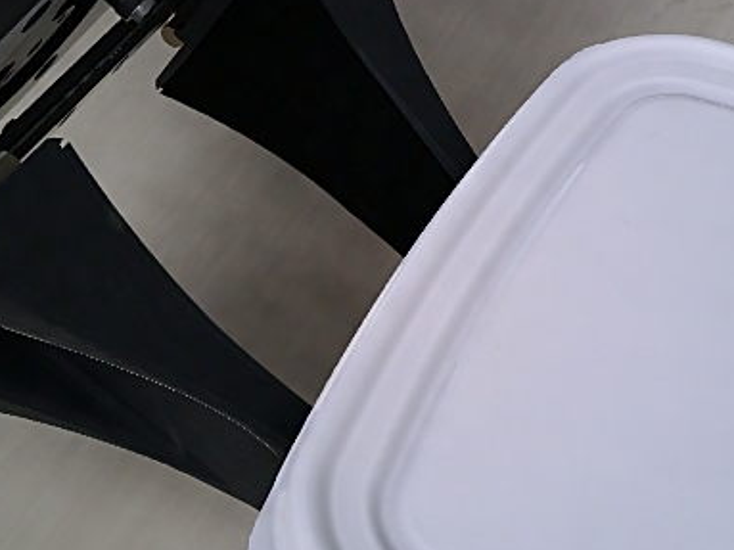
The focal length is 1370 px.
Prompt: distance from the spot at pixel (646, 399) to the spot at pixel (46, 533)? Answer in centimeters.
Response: 11.5

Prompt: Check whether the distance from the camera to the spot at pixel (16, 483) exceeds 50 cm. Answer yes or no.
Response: No

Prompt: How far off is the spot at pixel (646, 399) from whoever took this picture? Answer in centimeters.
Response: 18.8

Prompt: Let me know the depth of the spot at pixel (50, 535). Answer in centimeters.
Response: 24.5

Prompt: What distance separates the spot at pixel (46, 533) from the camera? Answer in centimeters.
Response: 24.6

